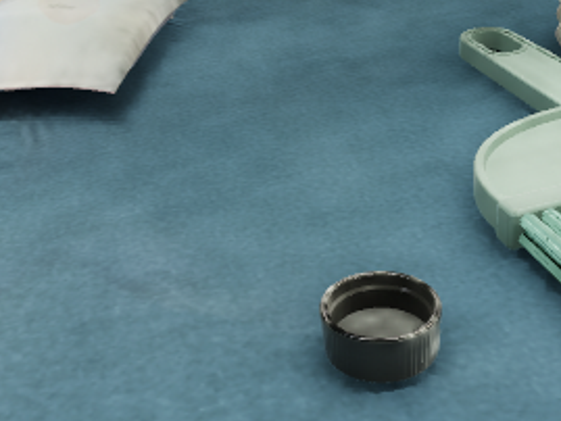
Would you mind estimating how wide the dark grey cap at pixel (366, 330) is?
about 0.025 m
